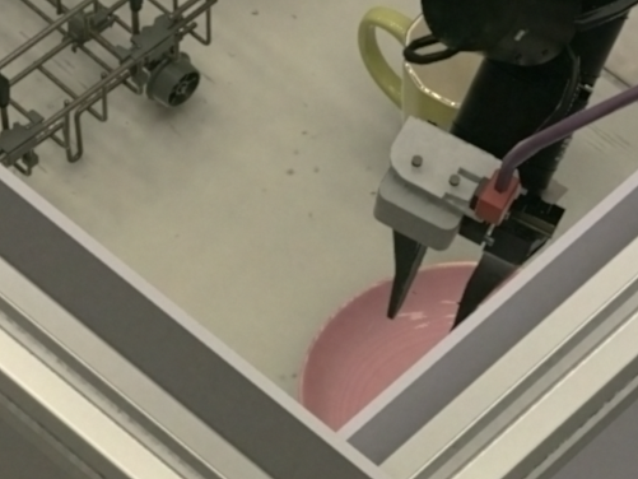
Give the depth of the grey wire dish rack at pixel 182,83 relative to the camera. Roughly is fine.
roughly 8ft
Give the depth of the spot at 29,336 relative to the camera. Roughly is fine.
roughly 4ft
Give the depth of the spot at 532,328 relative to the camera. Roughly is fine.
roughly 4ft
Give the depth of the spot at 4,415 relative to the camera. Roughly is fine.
roughly 4ft
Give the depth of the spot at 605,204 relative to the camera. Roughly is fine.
roughly 4ft
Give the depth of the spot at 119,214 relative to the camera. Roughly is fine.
roughly 8ft
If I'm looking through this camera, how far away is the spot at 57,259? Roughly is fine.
roughly 4ft
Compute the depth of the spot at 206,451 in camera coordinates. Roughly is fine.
roughly 4ft
